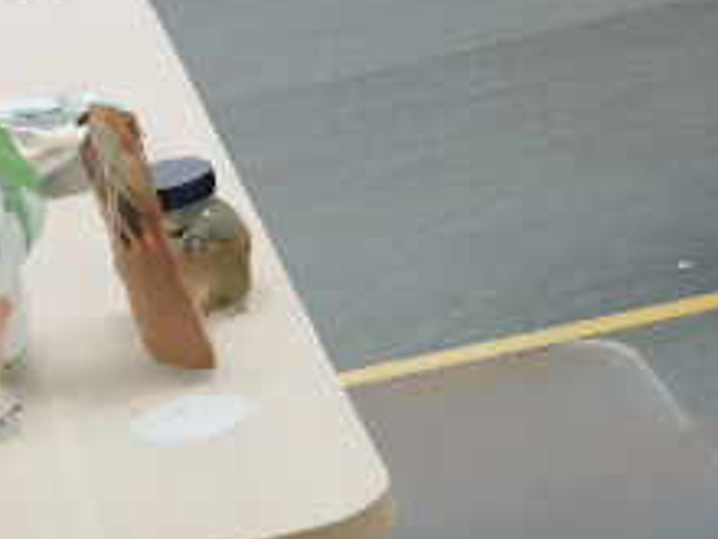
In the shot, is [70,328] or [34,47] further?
[34,47]

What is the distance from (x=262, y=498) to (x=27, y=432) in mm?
225

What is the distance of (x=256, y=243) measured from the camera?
233.8cm

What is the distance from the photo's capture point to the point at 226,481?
1950mm

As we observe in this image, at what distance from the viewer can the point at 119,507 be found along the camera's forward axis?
1.943 m

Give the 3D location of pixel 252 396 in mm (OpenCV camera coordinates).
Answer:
(-67, 81, 2068)

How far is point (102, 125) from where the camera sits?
6.918 ft

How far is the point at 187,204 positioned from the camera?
7.187 ft

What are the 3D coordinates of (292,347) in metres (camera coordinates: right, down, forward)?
(-0.044, 0.051, 2.135)

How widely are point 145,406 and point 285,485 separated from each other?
18.5 cm

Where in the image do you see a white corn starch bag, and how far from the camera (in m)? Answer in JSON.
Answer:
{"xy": [4, 210], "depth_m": 2.122}

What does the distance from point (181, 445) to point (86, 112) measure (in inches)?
10.09

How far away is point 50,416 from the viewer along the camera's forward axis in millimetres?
2098

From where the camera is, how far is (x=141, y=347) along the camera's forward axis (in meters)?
2.184

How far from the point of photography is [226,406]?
205.5 centimetres

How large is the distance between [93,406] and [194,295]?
5.38 inches

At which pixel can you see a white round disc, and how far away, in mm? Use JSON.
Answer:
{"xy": [200, 423], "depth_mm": 2038}

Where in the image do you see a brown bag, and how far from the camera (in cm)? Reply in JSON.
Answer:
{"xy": [109, 132], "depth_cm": 210.0}
